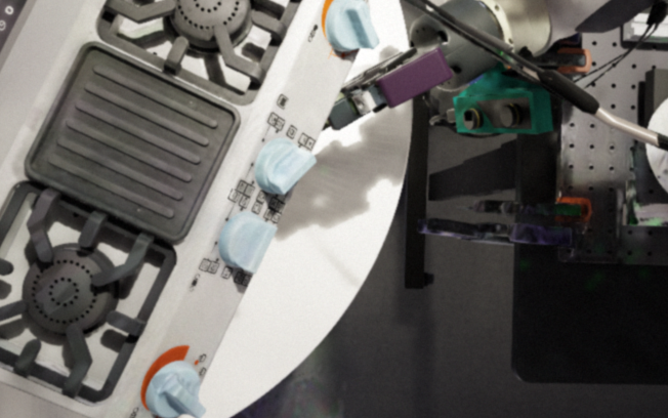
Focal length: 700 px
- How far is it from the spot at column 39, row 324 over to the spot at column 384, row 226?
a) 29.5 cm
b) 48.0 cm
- b
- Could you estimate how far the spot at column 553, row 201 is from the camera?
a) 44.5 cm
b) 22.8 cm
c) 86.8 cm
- c
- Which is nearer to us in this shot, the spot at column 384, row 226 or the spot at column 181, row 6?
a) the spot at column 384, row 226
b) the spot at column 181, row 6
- b
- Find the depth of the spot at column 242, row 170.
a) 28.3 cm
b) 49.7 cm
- b
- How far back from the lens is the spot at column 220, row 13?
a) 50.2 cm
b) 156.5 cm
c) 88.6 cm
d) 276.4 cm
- a
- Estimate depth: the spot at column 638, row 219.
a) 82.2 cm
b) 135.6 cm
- a
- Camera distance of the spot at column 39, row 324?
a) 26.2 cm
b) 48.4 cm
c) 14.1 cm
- b
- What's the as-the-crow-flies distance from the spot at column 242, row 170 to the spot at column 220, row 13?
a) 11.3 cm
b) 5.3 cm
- a
